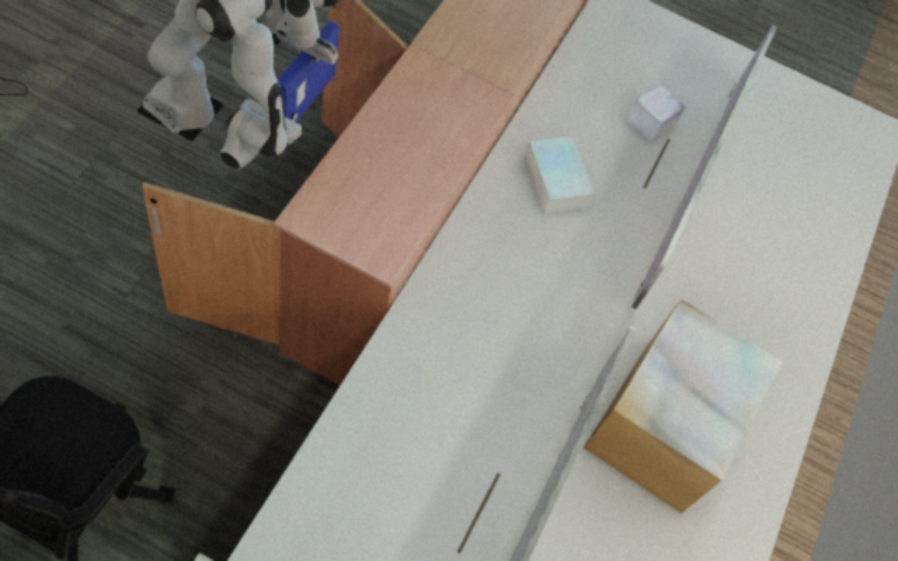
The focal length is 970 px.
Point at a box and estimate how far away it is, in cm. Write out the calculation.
Pixel: (662, 117)
Edges: (637, 131), (673, 95)
Size in the image = √((673 - 637)² + (131 - 95)²) = 51 px
Physical size ≈ 18.1 cm
Distance = focal length × physical size / size in the image = 970 × 18.1 / 51 = 344.3 cm
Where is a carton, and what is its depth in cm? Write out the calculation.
Pixel: (653, 425)
Edges: (639, 485), (734, 332)
Size in the image = √((734 - 639)² + (485 - 332)²) = 180 px
Physical size ≈ 52.6 cm
Distance = focal length × physical size / size in the image = 970 × 52.6 / 180 = 283.5 cm
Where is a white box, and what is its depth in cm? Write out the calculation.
Pixel: (554, 178)
Edges: (546, 139), (571, 210)
Size in the image = √((571 - 546)² + (210 - 139)²) = 75 px
Physical size ≈ 26.7 cm
Distance = focal length × physical size / size in the image = 970 × 26.7 / 75 = 345.3 cm
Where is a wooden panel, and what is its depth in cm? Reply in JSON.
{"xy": [213, 248], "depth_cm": 318.7}
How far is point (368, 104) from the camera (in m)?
3.248
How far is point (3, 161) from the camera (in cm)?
394.9
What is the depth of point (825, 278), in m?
3.368
